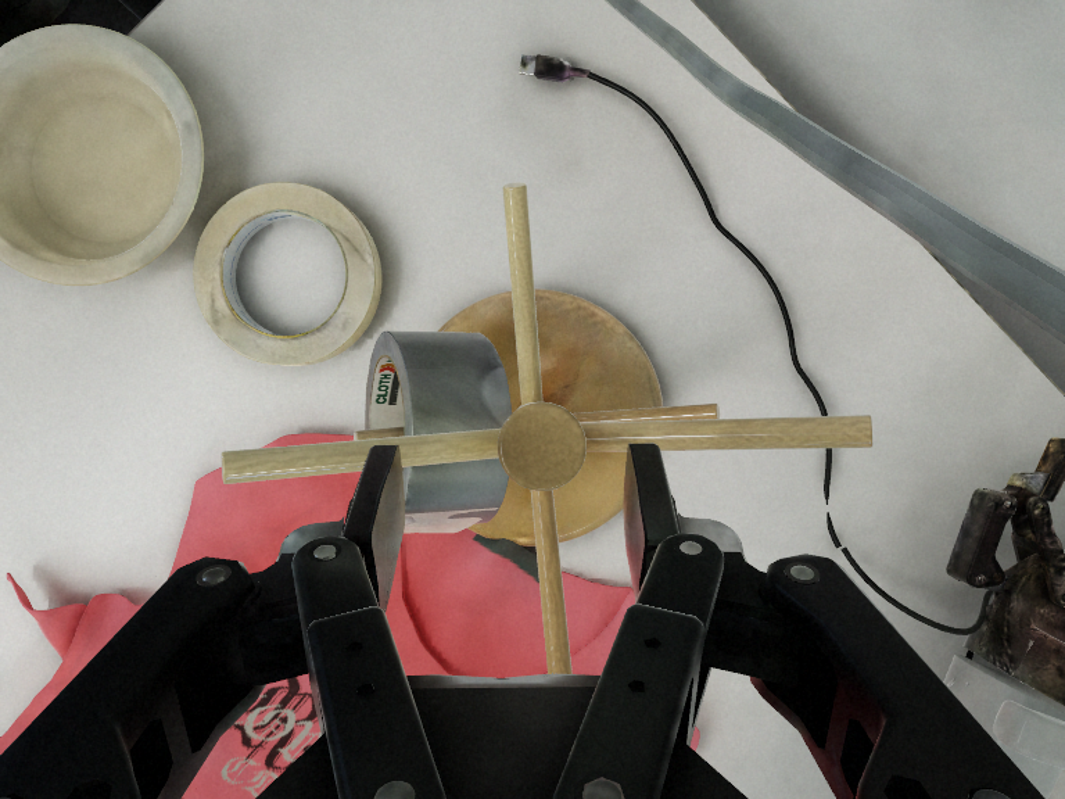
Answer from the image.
depth of the cream tape roll near x=255, y=346
about 548 mm
Give your best guess for how wide the cream tape roll near x=255, y=346 is.
about 119 mm
Checking: how far is the wooden mug tree from my camera right now?
about 221 mm
